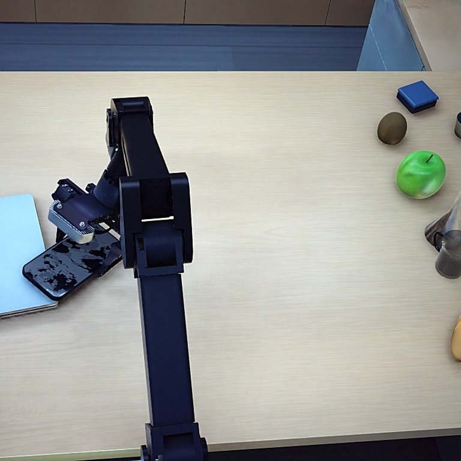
Along the camera's viewing axis, the blue tin located at 413,111 is 1.8 metres out.
The blue tin located at 413,111 and the green apple located at 416,184 sit about 0.2 metres from each other.
From the lens, the green apple located at 416,184 is about 1.6 metres away.
The distance from the dark transparent cup located at 451,261 to the kiwi fruit located at 391,127 is 0.3 metres.
